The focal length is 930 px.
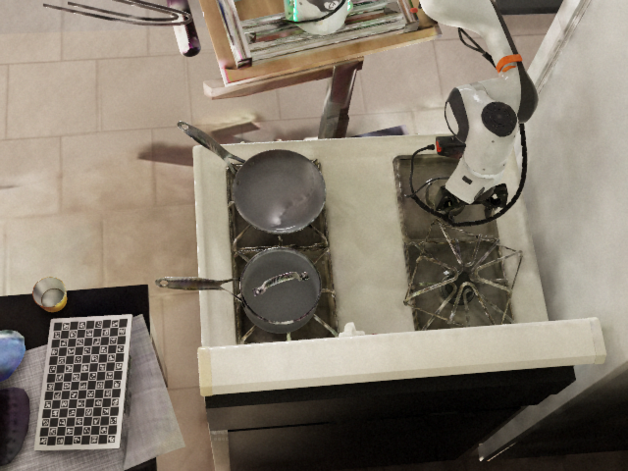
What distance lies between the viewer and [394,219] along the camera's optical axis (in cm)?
212.0

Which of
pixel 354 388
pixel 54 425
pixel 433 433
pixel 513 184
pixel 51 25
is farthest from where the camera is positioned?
pixel 51 25

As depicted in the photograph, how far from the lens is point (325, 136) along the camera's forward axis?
9.425 feet

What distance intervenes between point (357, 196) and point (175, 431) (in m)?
0.671

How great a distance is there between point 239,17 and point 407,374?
4.036 ft

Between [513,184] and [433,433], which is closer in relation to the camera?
[513,184]

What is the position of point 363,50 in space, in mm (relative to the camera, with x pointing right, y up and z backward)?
(134, 500, -2502)

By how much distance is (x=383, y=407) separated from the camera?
6.472 feet

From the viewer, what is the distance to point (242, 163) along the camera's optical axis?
2148 millimetres

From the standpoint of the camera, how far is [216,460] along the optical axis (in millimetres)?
2481

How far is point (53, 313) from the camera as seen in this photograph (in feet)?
7.041

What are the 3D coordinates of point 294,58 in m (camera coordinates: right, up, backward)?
(-0.051, 0.474, -2.477)

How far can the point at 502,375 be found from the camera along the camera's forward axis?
1.892 m

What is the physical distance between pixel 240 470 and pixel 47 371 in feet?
2.426

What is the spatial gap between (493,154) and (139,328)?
91.5 centimetres

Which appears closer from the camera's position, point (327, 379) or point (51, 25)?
point (327, 379)

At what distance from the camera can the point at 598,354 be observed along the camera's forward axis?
5.709 ft

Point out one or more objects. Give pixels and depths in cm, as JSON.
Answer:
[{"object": "burner grate", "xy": [235, 246], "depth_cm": 204.8}, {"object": "dark frying pan", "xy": [264, 199], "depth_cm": 207.1}, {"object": "checkered calibration board", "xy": [88, 353], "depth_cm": 207.6}]
